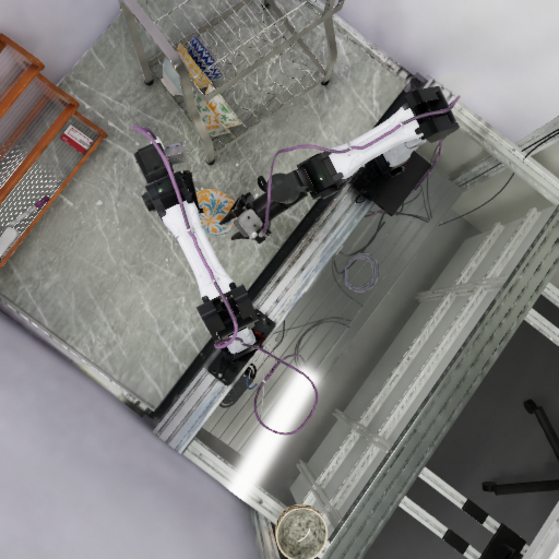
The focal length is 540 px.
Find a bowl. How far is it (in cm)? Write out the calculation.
Location: (306, 532)
Endpoints: (276, 533), (327, 533)
Span in the image = 327 - 276 = 51 px
Actual span ~ 12.1 cm
Distance = focal length * actual span / span in the image = 540 * 12.1 / 51 = 128.1 cm
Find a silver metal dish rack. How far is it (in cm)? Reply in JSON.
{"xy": [131, 9], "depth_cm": 100.2}
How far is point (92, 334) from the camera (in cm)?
134.8
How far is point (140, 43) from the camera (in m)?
1.21
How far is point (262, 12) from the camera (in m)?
1.47
